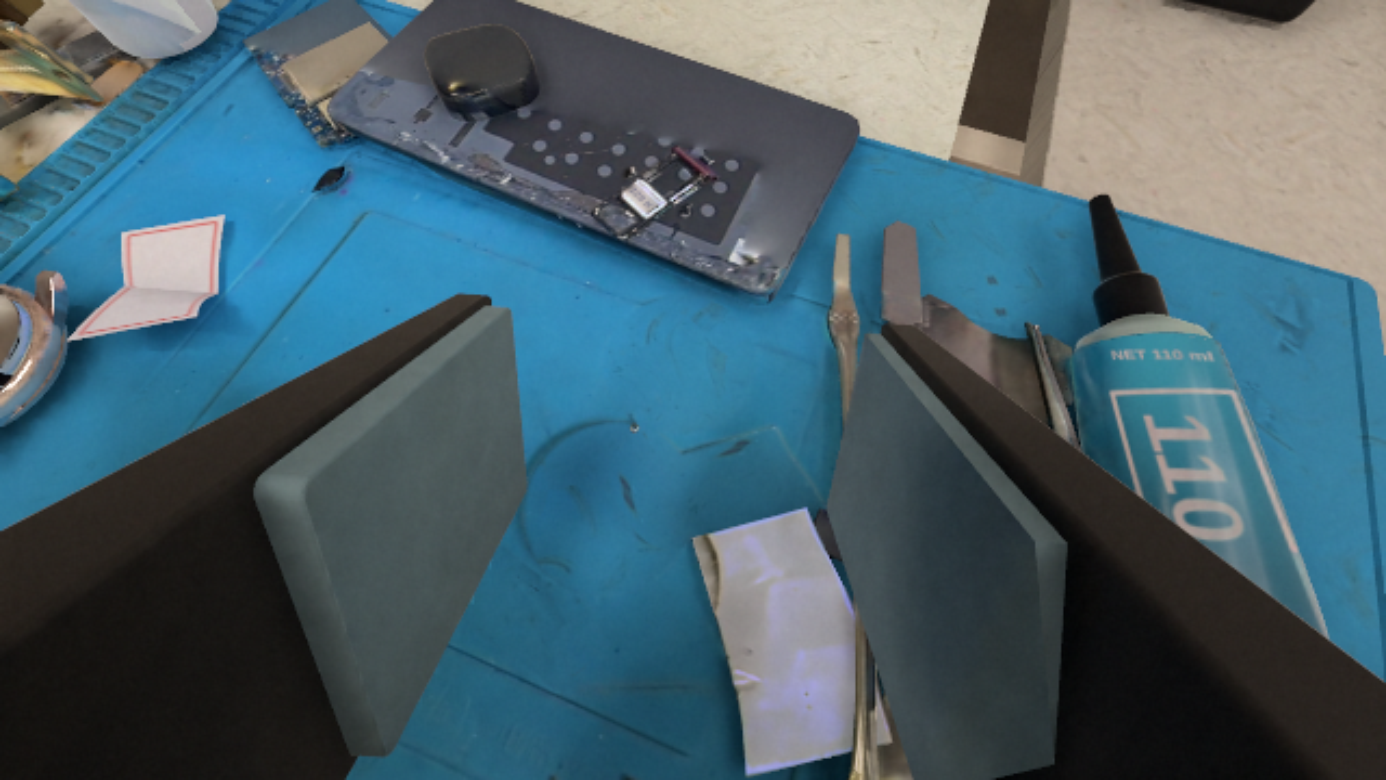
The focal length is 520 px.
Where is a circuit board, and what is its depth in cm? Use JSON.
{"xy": [289, 50], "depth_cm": 18.4}
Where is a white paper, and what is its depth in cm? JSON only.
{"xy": [776, 659], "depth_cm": 11.1}
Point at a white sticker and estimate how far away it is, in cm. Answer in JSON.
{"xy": [170, 274], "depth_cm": 14.9}
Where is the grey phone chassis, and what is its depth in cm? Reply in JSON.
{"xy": [761, 183], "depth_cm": 15.8}
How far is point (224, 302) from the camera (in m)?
0.148
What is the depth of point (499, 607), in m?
0.118
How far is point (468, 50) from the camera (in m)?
0.165
